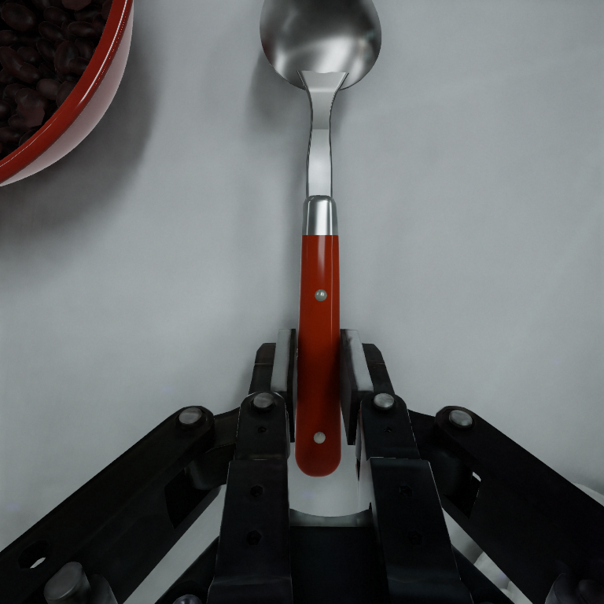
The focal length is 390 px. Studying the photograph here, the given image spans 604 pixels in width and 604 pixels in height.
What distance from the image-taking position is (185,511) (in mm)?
98

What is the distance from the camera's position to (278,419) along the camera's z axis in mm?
99

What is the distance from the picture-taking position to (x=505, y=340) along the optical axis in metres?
0.171

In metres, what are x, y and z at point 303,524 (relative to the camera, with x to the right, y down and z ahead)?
(0.000, 0.043, 0.076)

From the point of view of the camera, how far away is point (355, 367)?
4.71 inches

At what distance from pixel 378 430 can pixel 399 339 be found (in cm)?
8.1

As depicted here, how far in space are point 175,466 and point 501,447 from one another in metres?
0.075

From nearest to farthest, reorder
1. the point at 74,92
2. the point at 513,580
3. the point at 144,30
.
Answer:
the point at 513,580, the point at 74,92, the point at 144,30

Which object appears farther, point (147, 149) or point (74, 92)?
point (147, 149)

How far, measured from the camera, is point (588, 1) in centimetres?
16.7

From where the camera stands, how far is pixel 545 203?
0.556 ft

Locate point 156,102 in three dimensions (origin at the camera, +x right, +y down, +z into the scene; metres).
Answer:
(-0.062, -0.086, 0.169)

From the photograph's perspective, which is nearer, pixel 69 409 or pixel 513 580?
pixel 513 580

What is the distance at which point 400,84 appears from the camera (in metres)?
0.168

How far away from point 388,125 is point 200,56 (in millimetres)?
86

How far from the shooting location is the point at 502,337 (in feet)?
0.562

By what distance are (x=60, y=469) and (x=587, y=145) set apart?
270 mm
